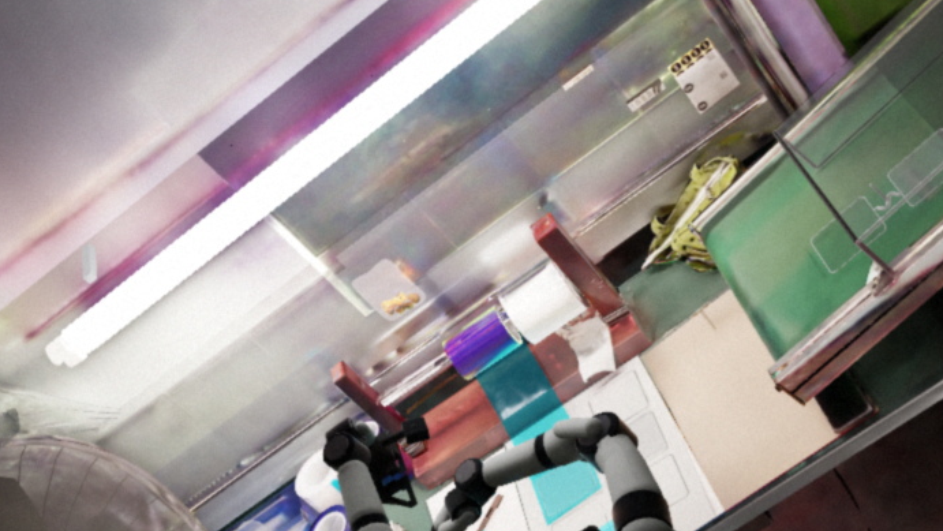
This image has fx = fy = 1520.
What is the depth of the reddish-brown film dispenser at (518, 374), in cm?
326.3
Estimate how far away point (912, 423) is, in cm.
351.8
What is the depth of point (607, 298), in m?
3.089
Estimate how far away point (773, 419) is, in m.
2.789
